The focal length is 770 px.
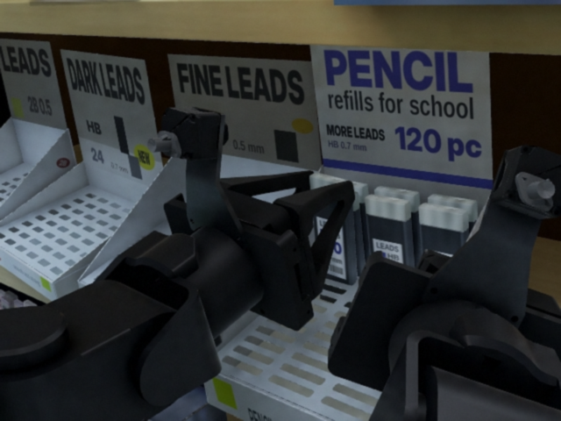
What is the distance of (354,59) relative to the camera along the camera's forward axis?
20.03 inches

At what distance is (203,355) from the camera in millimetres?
417

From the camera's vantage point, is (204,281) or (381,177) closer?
(204,281)

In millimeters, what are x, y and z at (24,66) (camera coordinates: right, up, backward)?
(-289, 163, -875)

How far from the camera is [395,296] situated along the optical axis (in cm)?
36.1

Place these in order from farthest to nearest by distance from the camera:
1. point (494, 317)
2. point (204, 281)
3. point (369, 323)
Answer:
point (204, 281), point (369, 323), point (494, 317)

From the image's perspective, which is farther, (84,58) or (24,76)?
(24,76)

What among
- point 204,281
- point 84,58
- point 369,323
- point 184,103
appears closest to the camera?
point 369,323

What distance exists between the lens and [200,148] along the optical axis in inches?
16.24

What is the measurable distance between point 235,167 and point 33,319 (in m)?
0.32

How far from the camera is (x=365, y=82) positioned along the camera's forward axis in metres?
0.51

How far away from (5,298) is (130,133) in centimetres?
41.5

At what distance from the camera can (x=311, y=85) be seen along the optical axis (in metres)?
0.58

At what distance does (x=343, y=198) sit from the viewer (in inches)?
19.77

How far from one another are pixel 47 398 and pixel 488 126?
29.0cm

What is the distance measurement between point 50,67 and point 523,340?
64.6cm

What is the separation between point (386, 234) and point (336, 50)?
127mm

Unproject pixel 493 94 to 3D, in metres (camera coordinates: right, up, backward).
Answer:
(0.184, 0.100, -0.669)

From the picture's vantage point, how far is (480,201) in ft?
1.60

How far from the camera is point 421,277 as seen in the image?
0.36m

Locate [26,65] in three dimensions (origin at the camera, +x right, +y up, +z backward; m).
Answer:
(-0.285, 0.163, -0.871)

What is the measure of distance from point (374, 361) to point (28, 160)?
2.274 ft

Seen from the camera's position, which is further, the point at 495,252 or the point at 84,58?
the point at 84,58
